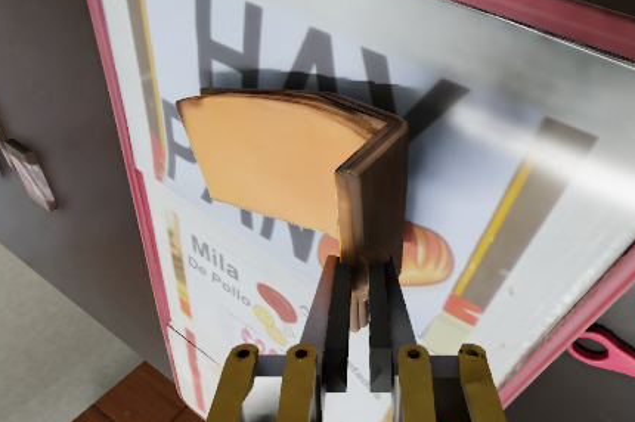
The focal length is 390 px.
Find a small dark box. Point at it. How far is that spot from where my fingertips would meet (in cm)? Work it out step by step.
Where the fingertips would meet: at (359, 276), depth ~ 20.0 cm
Small dark box: at (34, 188), depth ~ 63.6 cm
Forward = object depth - fingertip depth = 63.6 - 20.0 = 43.6 cm
Right of the fingertips ~ -53.0 cm
Down from the fingertips ~ -6.9 cm
Distance = sqrt(forward**2 + right**2 + down**2) = sqrt(43.6**2 + (-53.0)**2 + (-6.9)**2) = 69.0 cm
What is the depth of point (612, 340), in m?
0.25
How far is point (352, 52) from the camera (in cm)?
23.6
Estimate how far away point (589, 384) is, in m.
0.28
